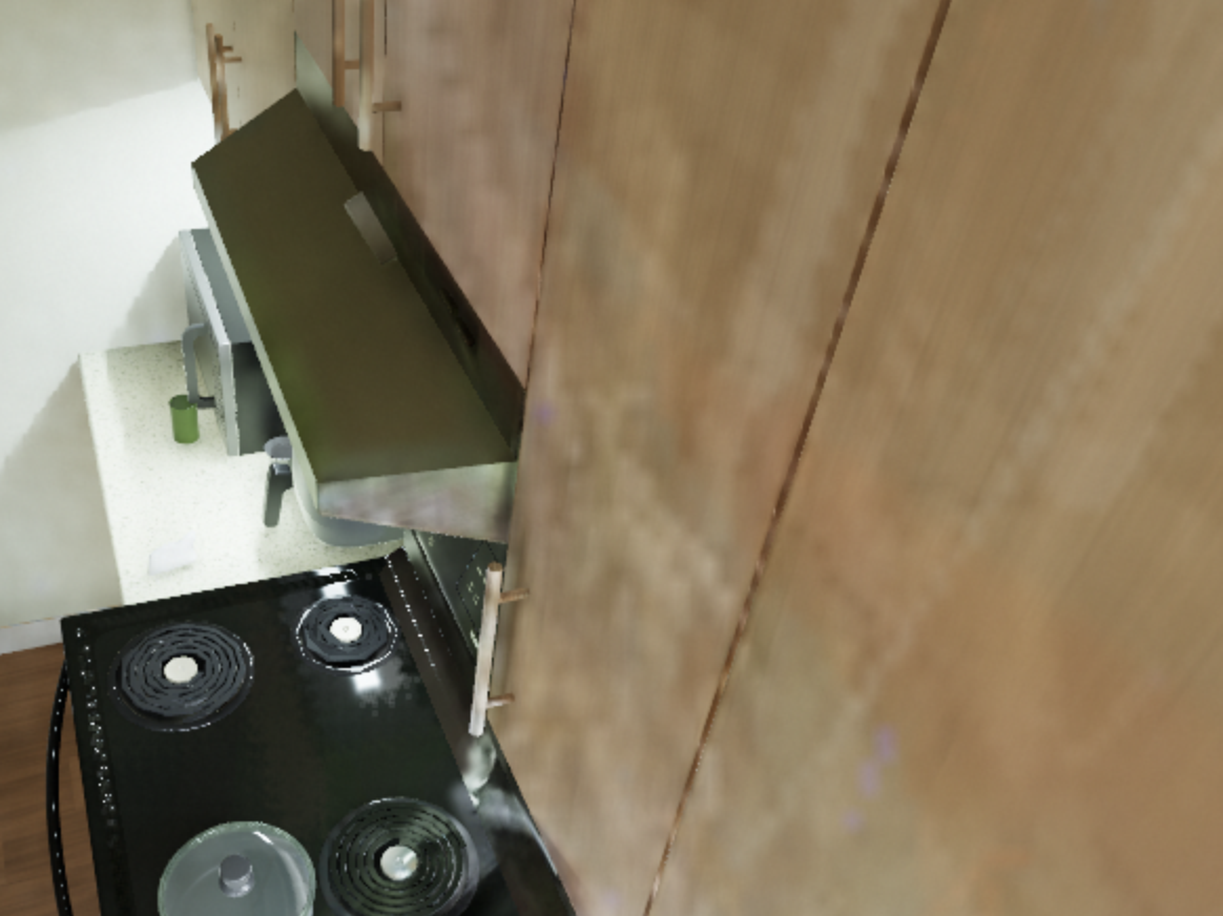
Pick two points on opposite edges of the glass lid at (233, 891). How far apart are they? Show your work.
Actual size ≈ 19.1 cm
Opposite edges: (157, 891), (315, 891)
Size in the image = 315 - 157 = 158 px
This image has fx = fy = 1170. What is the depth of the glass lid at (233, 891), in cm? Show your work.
Distance = focal length * actual size / size in the image = 1170 * 19.1 / 158 = 141.4 cm
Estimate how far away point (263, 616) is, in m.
1.919
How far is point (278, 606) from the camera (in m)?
1.940
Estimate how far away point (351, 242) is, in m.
1.177
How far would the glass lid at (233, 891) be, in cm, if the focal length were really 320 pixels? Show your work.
Distance = focal length * actual size / size in the image = 320 * 19.1 / 158 = 38.7 cm
